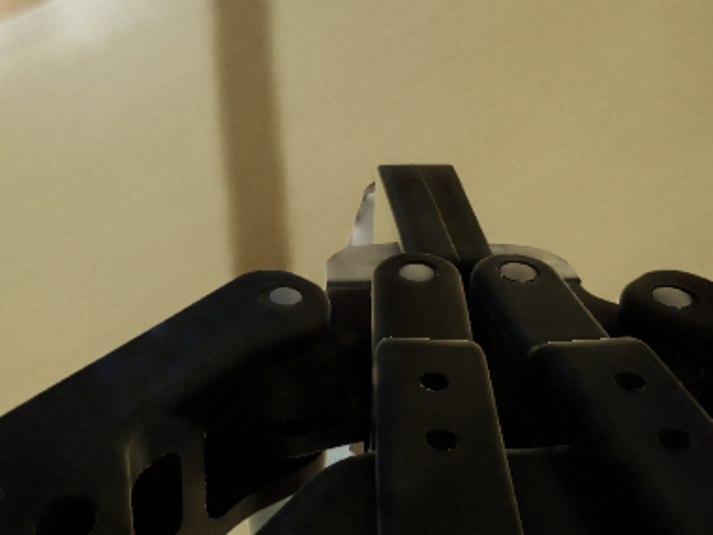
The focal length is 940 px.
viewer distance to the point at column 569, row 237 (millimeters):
335
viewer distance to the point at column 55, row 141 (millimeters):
310
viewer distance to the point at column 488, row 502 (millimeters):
85
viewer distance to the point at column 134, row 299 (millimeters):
316
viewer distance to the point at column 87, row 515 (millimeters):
89
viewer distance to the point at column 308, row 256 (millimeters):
323
